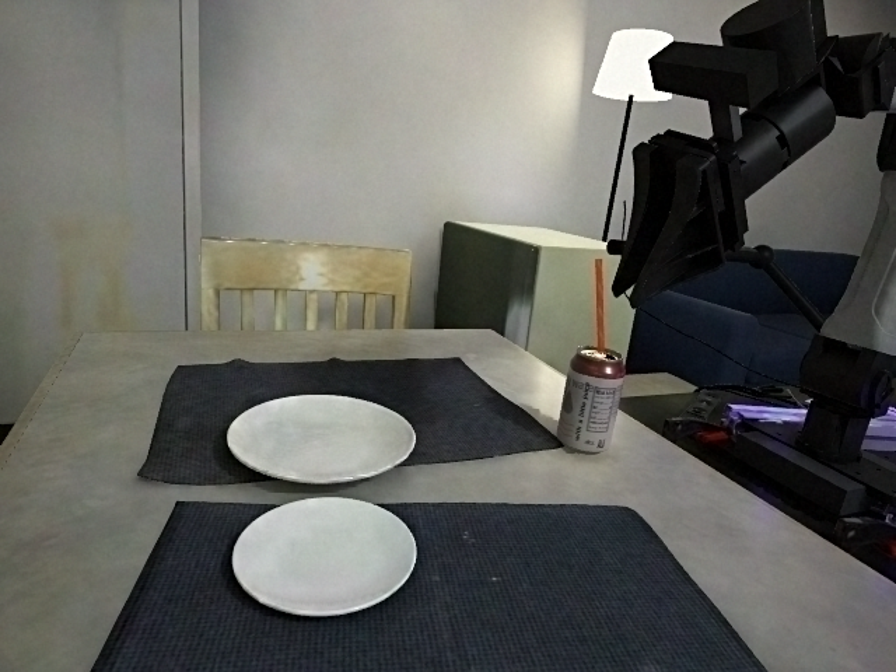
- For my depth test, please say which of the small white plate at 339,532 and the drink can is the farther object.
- The farther one is the drink can.
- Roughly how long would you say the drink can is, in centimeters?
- Roughly 12.2 centimeters at its longest.
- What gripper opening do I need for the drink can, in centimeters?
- About 6.3 centimeters, judging by the image.
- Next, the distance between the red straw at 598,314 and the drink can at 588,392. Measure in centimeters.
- That's roughly 9.6 centimeters.
